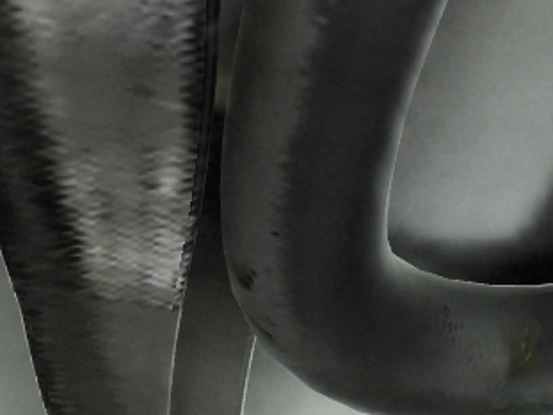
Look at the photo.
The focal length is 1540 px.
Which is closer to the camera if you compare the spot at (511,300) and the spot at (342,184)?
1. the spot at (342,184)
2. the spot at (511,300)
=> 1
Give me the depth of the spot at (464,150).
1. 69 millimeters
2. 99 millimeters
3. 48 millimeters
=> 2
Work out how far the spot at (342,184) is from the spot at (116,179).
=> 13 millimeters
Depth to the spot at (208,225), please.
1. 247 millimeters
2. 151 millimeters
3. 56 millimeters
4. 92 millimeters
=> 4
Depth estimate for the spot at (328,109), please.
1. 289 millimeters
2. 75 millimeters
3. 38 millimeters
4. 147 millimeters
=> 2
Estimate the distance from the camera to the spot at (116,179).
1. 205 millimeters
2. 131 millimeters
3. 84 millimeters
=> 3
